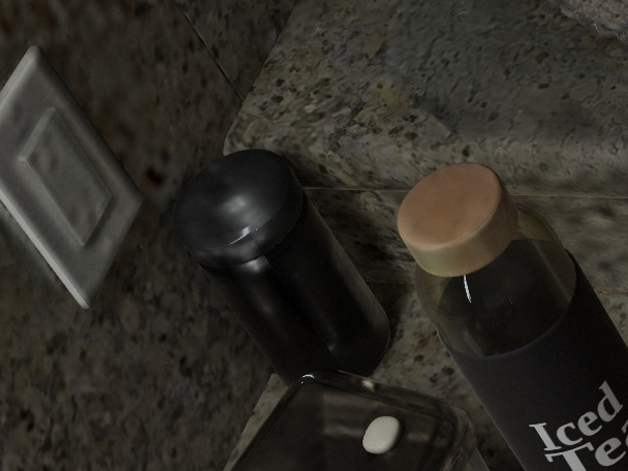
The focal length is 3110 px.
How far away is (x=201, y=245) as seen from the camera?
1.56 metres

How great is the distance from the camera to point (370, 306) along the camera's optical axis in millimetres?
1629

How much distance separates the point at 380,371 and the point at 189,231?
138mm

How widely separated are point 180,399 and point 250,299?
2.64 inches

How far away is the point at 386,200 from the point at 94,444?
20.1 cm

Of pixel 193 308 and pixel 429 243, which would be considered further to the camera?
pixel 193 308

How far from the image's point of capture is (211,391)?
5.341 feet

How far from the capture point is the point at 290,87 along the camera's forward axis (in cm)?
163.5

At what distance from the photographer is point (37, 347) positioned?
1513mm

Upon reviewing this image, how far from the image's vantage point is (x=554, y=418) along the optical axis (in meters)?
1.40

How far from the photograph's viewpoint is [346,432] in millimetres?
1516

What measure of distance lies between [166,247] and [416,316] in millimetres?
147

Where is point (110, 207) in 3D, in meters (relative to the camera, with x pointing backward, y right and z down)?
(-1.544, -0.101, -0.014)

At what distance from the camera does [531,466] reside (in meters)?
1.43

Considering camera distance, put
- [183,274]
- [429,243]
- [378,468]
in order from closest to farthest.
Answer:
[429,243] → [378,468] → [183,274]

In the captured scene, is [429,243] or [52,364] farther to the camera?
[52,364]

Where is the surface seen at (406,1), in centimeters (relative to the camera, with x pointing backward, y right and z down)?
(-163.9, 4.9, -12.3)

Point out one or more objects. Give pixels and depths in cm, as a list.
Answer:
- black container (324,308): 159.9 cm
